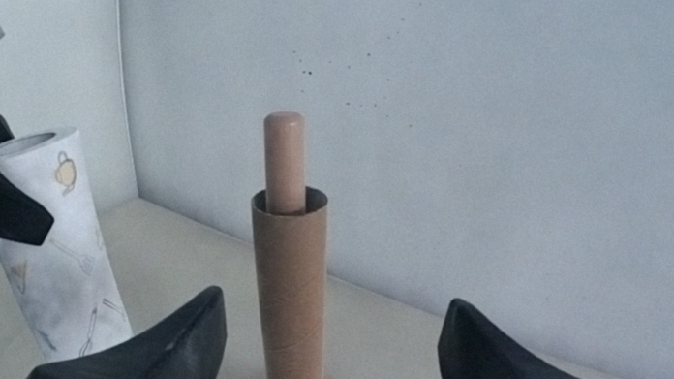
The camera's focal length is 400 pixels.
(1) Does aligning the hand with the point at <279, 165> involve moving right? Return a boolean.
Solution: false
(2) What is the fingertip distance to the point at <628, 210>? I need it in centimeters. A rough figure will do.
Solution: Measured at the fingertips, my distance to the point at <628, 210> is 40 cm.
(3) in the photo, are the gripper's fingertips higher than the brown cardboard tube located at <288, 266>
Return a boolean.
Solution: False.
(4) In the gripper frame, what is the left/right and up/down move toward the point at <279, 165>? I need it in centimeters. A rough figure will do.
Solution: The alignment correction needed for the point at <279, 165> in the gripper's frame is 3 cm to the left and 2 cm up.
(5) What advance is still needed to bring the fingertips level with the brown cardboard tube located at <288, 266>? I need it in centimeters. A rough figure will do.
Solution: Looking down the gripper's axis, the fingertips are behind the brown cardboard tube located at <288, 266> by 12 cm.
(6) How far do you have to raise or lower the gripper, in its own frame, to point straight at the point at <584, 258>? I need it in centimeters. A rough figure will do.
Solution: The up/down offset of the point at <584, 258> from the tool axis, in the tool frame, is 11 cm down.
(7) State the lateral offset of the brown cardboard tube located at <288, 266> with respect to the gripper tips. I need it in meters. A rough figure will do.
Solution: The lateral shift required before the jaws line up with the brown cardboard tube located at <288, 266> is 0.03 m to the left.
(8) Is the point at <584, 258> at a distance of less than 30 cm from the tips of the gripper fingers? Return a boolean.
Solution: false
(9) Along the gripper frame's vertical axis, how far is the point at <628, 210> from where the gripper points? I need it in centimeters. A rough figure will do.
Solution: The gripper's vertical error to the point at <628, 210>, expressed in its own frame, is 4 cm down.
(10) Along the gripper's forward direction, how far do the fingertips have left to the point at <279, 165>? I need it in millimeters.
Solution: The forward offset of the point at <279, 165> from the gripper's fingertips along the gripper's axis is 126 mm.
